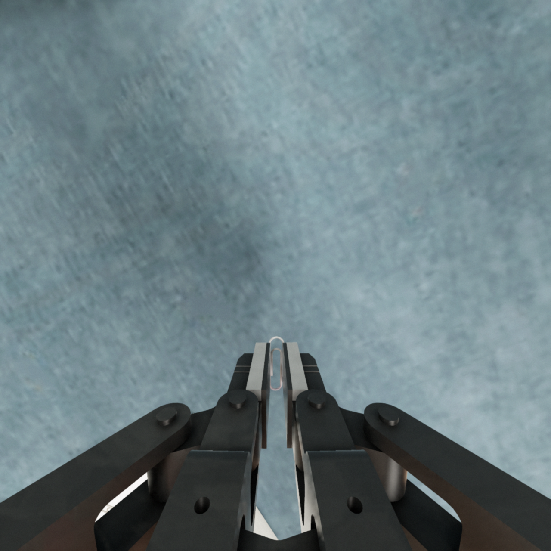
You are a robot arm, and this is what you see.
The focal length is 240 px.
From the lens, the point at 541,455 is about 7.6 inches away.
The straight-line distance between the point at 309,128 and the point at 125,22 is 4.8 inches.
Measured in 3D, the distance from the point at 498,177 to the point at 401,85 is 3.4 inches.
